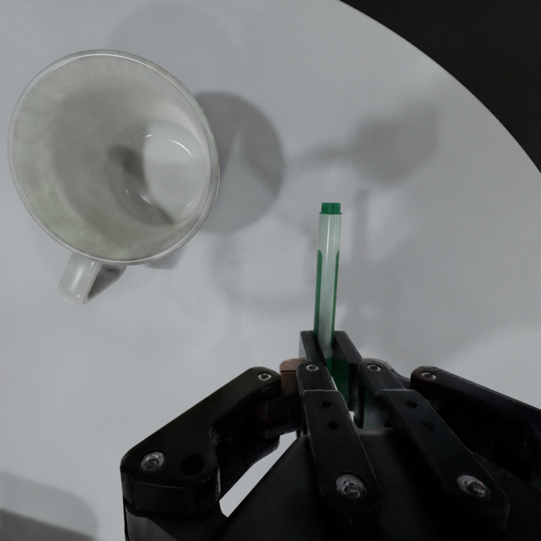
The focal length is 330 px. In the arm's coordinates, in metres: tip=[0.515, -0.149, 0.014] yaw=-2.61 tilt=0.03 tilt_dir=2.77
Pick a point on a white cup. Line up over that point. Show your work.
White cup: at (85, 183)
Where the gripper would land: (298, 294)
Error right in the picture ≈ -0.133 m
Error up in the picture ≈ 0.083 m
Picture right, in the arm's axes = (cos(yaw), sin(yaw)) = (cos(-2.61), sin(-2.61)) = (-0.862, -0.507)
Picture up, in the arm's axes = (-sin(yaw), cos(yaw)) = (0.507, -0.862)
Move = error right × picture right + error up × picture up = -0.133 × (-0.862, -0.507) + 0.083 × (0.507, -0.862) = (0.157, -0.004) m
Target = tip + move = (0.515, -0.149) + (0.157, -0.004) = (0.672, -0.153) m
Length of the move = √(0.157² + (-0.004)²) = 0.157 m
Lined up already (within 0.02 m)? 0.157 ≥ 0.02, so no
